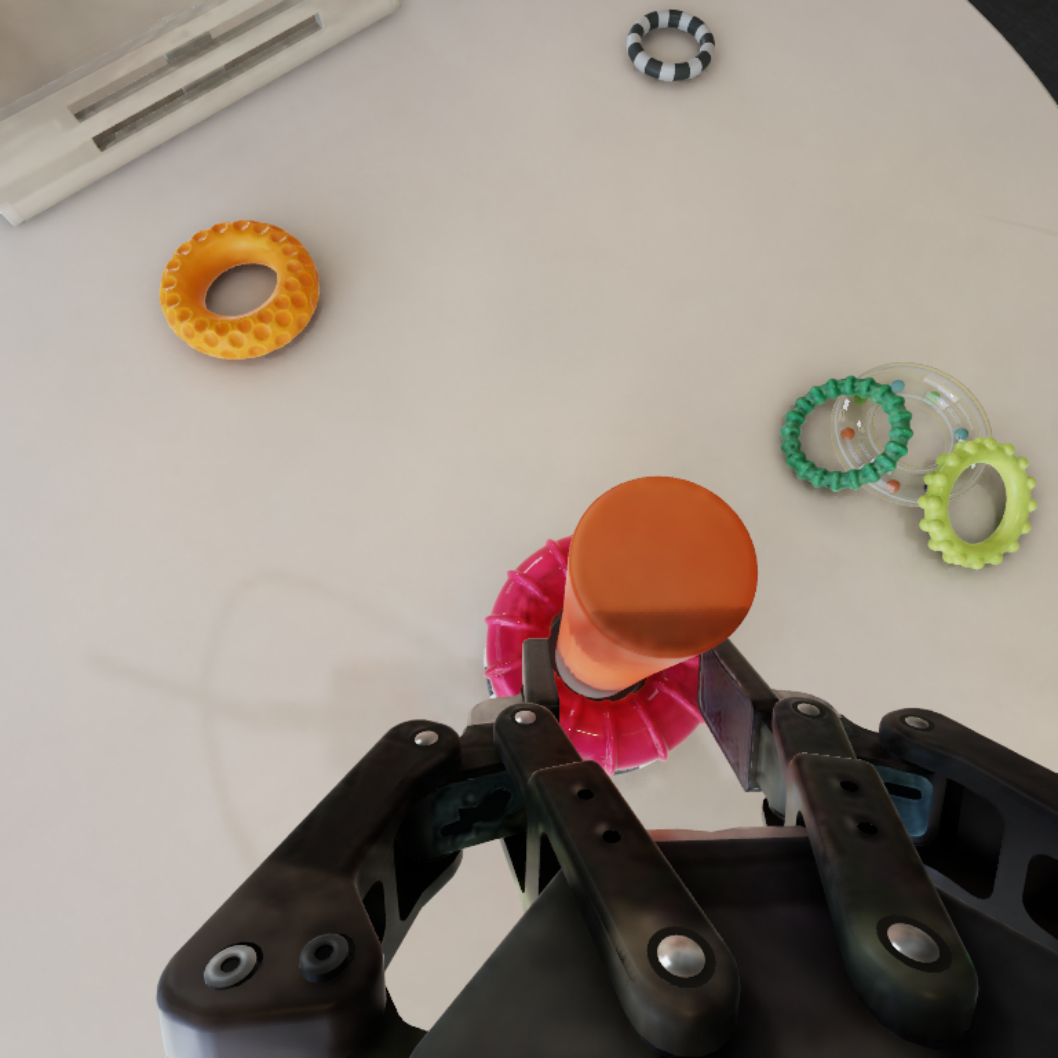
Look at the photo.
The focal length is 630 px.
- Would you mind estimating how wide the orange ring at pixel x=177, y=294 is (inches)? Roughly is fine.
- 3 inches.
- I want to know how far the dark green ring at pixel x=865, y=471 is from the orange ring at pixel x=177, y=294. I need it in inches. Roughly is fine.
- 15 inches.
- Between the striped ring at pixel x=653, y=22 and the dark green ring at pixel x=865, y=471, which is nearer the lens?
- The dark green ring.
